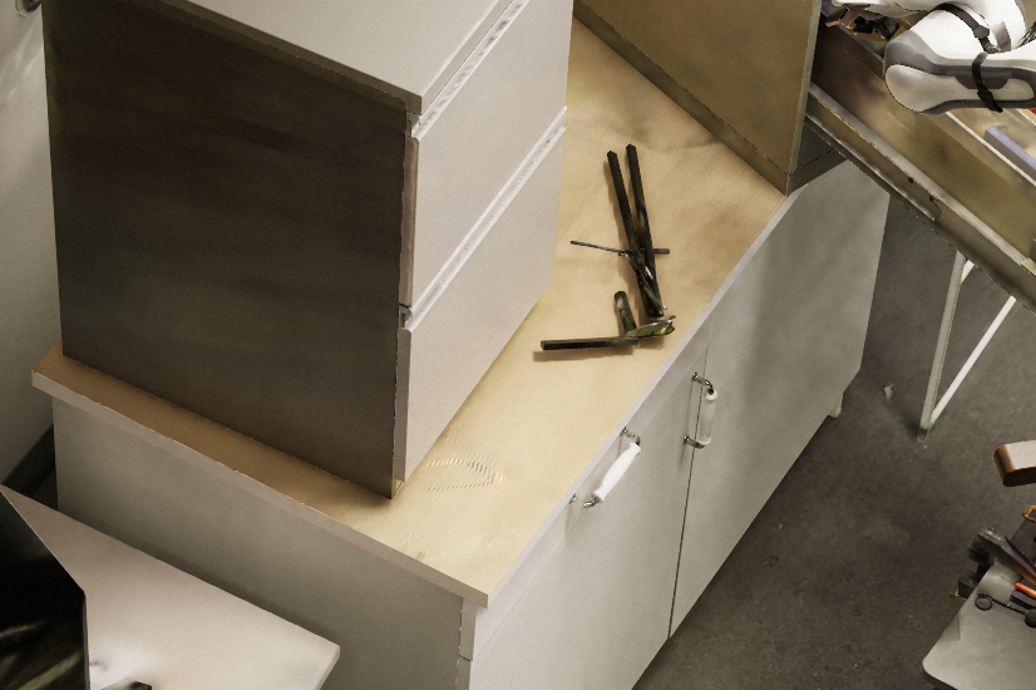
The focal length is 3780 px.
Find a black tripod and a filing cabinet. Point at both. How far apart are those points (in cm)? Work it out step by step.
Black tripod: at (644, 282), depth ≈ 470.7 cm
Filing cabinet: at (272, 94), depth ≈ 409.0 cm
Difference across the image ≈ 45.0 cm
Depth difference = 470.7 - 409.0 = 61.7 cm
Straight-line distance = sqrt(difference across the image^2 + depth difference^2) = sqrt(45.0^2 + 61.7^2) = 76.4 cm
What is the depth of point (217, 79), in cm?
411.6
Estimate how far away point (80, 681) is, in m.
4.192
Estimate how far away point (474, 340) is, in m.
4.480
